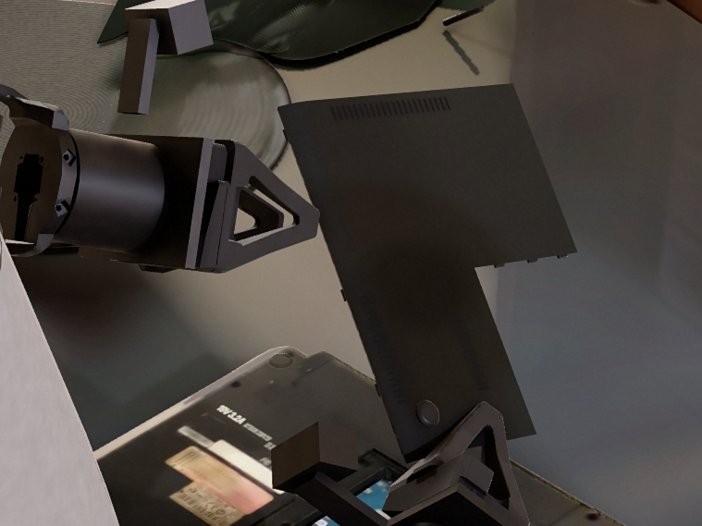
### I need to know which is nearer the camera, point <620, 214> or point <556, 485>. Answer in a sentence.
It's point <556, 485>.

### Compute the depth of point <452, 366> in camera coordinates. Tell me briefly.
1.48 m or so.

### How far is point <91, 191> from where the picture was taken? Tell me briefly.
Depth: 1.34 m.

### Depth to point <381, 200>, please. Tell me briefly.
Looks like 1.50 m.

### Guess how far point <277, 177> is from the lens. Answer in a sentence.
I'd say 1.41 m.

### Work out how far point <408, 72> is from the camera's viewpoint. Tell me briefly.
Depth: 2.16 m.

